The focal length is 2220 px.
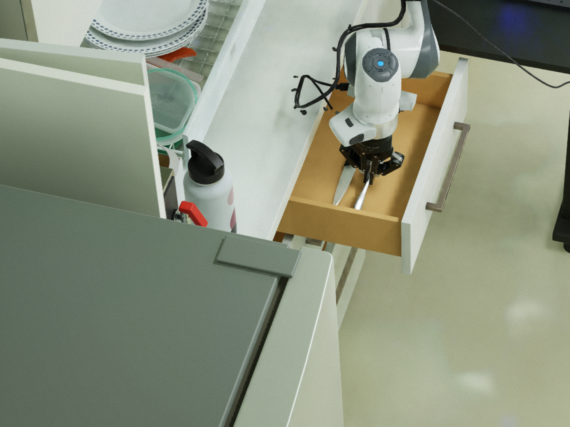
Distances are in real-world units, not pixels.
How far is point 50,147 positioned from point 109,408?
568mm

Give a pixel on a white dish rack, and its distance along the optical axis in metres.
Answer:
(230, 59), 4.371 metres

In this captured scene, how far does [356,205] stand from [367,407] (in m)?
0.729

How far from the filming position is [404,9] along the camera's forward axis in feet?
13.937

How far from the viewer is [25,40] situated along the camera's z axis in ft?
12.060

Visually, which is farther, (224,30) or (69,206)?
(224,30)

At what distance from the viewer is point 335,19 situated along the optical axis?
455.5cm

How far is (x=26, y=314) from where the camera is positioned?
299.1 cm

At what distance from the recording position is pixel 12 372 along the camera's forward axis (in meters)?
2.930

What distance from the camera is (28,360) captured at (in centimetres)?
294.1

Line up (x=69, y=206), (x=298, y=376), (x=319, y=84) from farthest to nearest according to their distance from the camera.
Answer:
(x=319, y=84), (x=69, y=206), (x=298, y=376)

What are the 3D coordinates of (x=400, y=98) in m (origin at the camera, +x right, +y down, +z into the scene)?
(0.225, -0.225, 4.330)

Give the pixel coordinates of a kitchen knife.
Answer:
(348, 168)

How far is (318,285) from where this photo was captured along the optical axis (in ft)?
9.848

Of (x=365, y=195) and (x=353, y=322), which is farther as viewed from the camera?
(x=353, y=322)

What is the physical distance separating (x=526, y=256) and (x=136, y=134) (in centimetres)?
216.3

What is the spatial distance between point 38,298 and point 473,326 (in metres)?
2.238

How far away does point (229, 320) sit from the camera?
9.743ft

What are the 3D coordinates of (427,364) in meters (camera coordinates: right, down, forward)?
(0.324, 0.343, 5.041)
